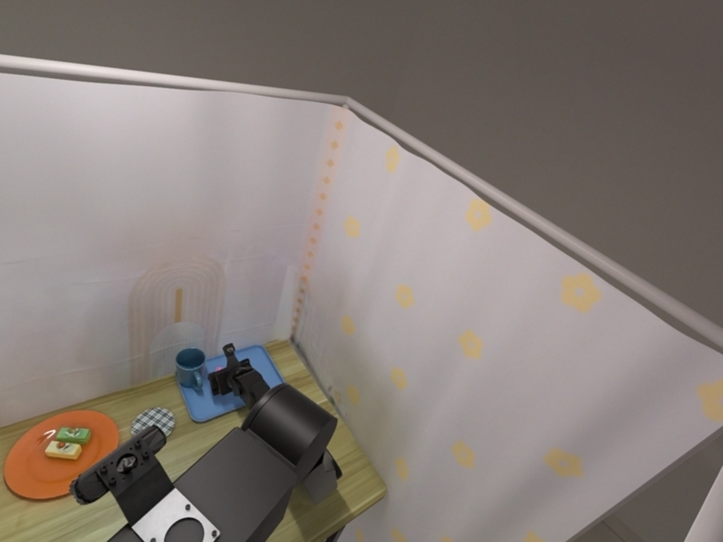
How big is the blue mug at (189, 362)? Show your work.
True span ≈ 12.4 cm
Endpoints: (186, 388), (192, 347)
Span in the image = √((192 - 186)² + (388 - 347)²) = 41 px
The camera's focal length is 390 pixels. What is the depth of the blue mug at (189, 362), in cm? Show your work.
Distance = focal length × true span / span in the image = 390 × 12.4 / 41 = 118.0 cm
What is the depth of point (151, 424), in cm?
108.3
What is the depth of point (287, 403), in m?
0.59
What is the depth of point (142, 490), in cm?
42.9
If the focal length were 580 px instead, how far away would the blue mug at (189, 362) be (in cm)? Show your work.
Distance = focal length × true span / span in the image = 580 × 12.4 / 41 = 175.4 cm
